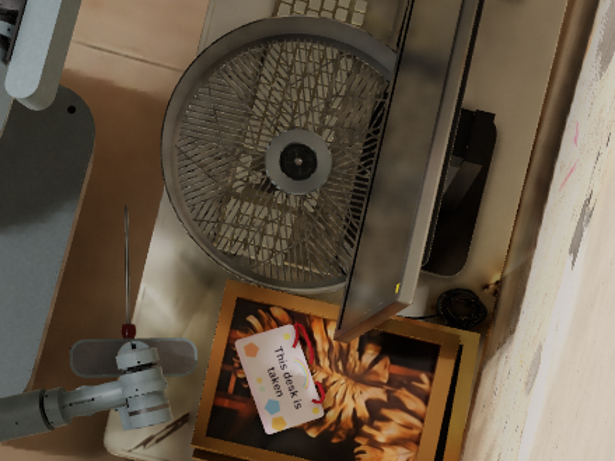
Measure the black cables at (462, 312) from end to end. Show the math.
Real size ≈ 6.2 cm
Edges: (446, 290), (474, 327)
Apparent size = sqrt((474 - 446)^2 + (327 - 290)^2) = 46 px
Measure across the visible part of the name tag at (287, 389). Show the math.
Real size ≈ 13.0 cm
Edges: (268, 330), (299, 424)
Apparent size = sqrt((299 - 268)^2 + (424 - 330)^2) = 99 px
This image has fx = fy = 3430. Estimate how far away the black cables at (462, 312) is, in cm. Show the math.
Distance = focal length * real size / apparent size = 3430 * 6.2 / 46 = 462.3 cm
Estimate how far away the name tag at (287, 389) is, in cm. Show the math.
Distance = focal length * real size / apparent size = 3430 * 13.0 / 99 = 450.4 cm
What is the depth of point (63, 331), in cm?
527.6
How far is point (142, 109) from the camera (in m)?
5.344
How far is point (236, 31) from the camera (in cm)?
459.0
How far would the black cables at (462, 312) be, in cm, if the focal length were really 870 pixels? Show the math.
Distance = focal length * real size / apparent size = 870 * 6.2 / 46 = 117.3 cm
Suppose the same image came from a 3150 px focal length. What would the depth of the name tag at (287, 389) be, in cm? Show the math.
Distance = focal length * real size / apparent size = 3150 * 13.0 / 99 = 413.6 cm
